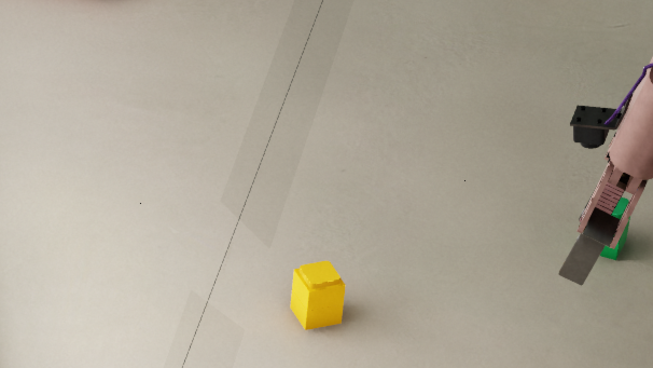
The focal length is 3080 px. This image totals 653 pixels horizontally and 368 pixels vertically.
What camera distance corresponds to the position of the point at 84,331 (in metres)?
2.433

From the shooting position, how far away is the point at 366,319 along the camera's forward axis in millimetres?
2477

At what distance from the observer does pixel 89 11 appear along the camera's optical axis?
9.265ft

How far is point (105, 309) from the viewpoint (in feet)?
8.067

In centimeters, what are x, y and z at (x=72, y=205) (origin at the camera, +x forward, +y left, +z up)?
(257.2, 21.3, -1.8)

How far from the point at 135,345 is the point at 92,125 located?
31.0 centimetres

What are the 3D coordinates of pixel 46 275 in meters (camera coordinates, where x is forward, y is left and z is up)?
(2.489, 0.227, -0.074)

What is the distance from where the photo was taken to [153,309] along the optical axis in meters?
2.464

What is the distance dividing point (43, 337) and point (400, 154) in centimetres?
40.9

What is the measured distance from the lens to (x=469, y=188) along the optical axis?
104.01 inches

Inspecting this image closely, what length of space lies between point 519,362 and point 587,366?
5.4 centimetres

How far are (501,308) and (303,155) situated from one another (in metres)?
0.257

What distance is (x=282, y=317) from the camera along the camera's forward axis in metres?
2.470

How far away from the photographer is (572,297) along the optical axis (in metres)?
2.526

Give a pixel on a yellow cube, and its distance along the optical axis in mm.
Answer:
[324,301], 2450 mm

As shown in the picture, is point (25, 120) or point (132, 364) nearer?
point (132, 364)
